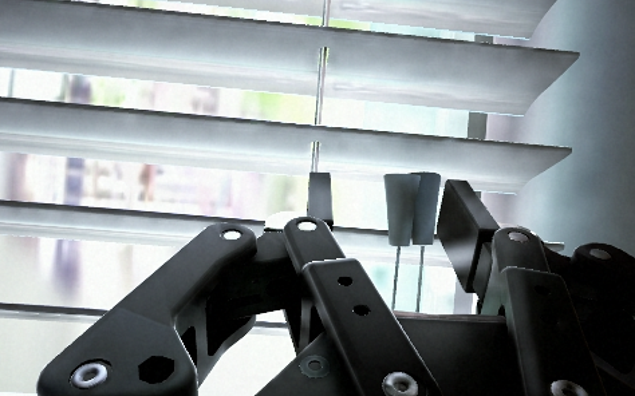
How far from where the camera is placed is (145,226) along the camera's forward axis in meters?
0.223

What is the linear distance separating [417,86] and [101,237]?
0.181 m

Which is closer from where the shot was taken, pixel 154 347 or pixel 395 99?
pixel 154 347

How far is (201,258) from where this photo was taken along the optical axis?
10.4 centimetres

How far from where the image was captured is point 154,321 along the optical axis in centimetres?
8.5

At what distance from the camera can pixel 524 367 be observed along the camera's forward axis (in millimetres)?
76

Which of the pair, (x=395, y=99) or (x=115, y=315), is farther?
(x=395, y=99)

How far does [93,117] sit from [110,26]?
4.2 cm

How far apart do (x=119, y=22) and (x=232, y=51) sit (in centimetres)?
5.0

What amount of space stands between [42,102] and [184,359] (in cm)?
17.1

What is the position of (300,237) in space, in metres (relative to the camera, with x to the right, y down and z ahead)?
(-0.004, 0.009, 0.115)

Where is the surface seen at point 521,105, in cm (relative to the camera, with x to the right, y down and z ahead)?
(11.0, -5.0, 25.7)

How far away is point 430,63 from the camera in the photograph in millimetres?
227

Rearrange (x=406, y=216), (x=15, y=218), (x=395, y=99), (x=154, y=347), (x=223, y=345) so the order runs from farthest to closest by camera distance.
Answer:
1. (x=395, y=99)
2. (x=15, y=218)
3. (x=406, y=216)
4. (x=223, y=345)
5. (x=154, y=347)

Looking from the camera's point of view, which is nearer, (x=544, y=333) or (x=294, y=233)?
(x=544, y=333)

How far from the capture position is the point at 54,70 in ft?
0.827

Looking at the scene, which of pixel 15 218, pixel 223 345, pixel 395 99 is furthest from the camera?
pixel 395 99

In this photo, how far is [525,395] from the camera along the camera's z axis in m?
0.072

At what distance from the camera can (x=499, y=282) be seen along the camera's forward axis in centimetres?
10.7

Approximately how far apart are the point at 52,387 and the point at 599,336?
0.407 ft

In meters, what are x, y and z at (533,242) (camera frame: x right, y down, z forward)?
(0.055, 0.011, 0.120)

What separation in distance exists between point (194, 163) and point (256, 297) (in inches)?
5.82

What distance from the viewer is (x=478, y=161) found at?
0.229m
